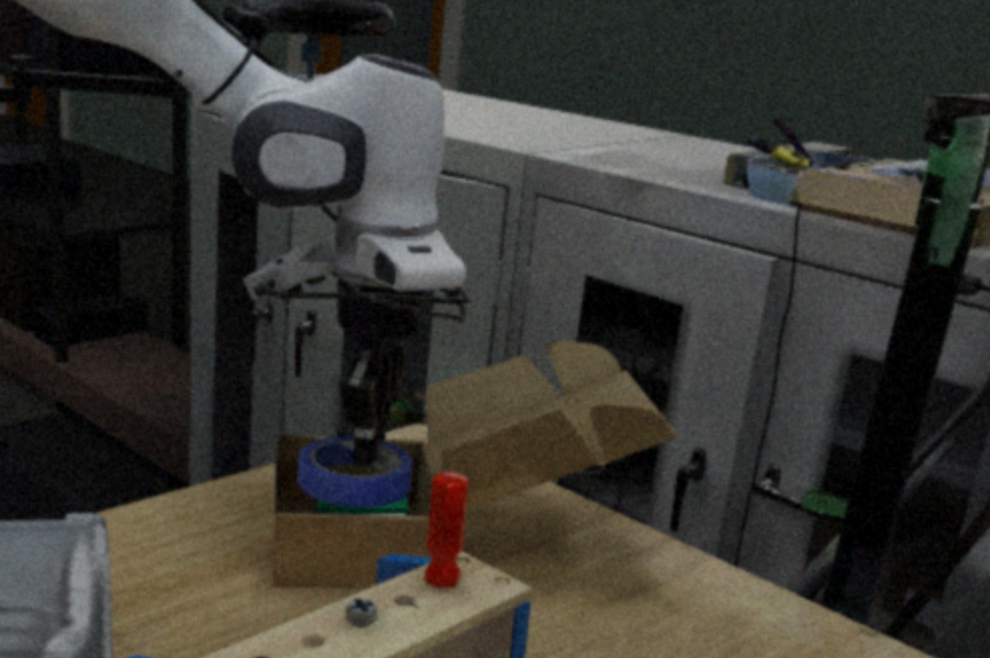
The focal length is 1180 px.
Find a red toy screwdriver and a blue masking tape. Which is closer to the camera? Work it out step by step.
Red toy screwdriver: at (442, 500), depth ≈ 79.0 cm
Blue masking tape: at (338, 494), depth ≈ 102.7 cm
Compare the depths: 79.0 < 102.7
Answer: red toy screwdriver
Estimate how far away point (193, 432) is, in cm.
273.6
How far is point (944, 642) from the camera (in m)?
1.54
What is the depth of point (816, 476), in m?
1.62
